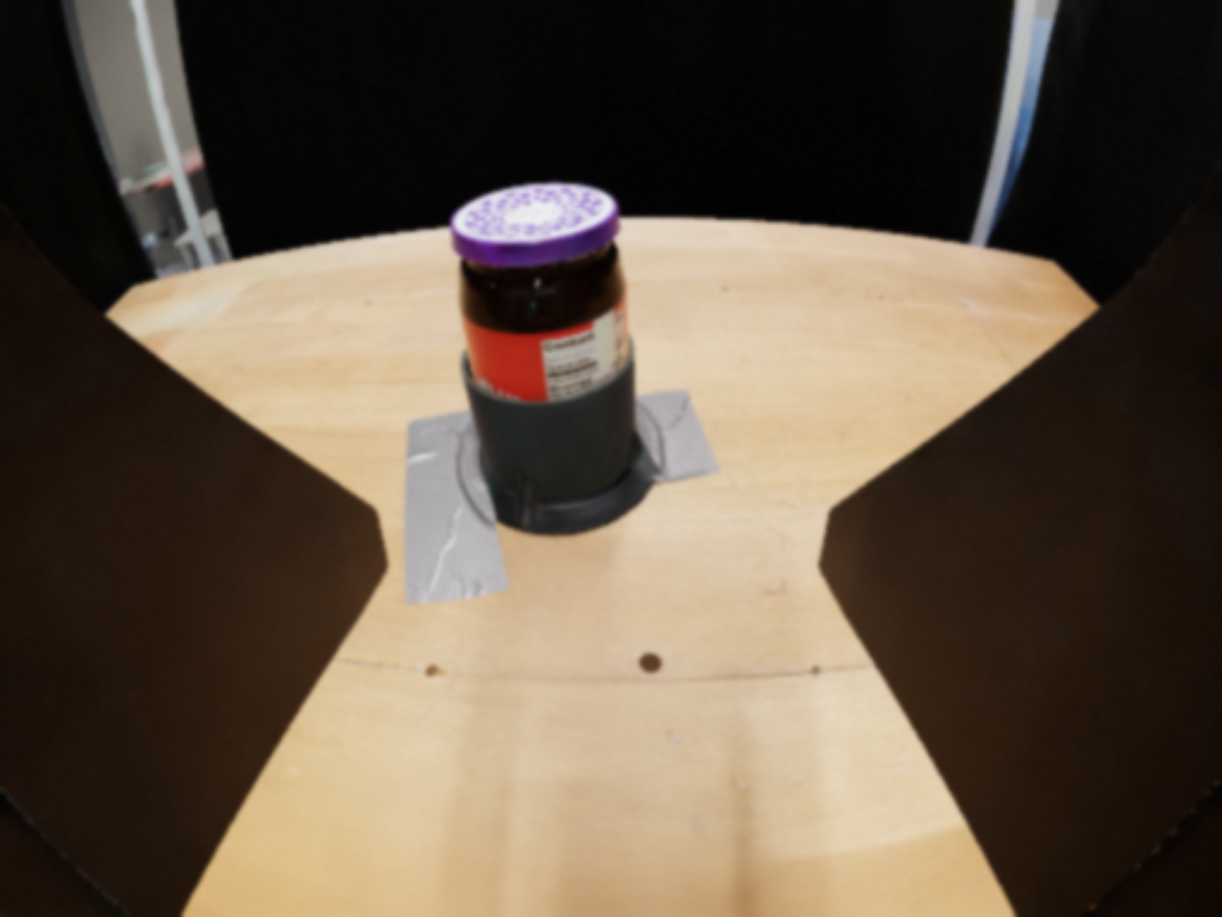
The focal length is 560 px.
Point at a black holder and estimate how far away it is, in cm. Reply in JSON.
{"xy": [571, 438], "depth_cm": 23.7}
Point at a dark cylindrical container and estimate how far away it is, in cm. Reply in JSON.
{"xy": [547, 352], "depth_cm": 20.7}
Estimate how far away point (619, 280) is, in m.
0.212
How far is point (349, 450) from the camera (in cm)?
30.4
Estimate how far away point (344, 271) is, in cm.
47.3
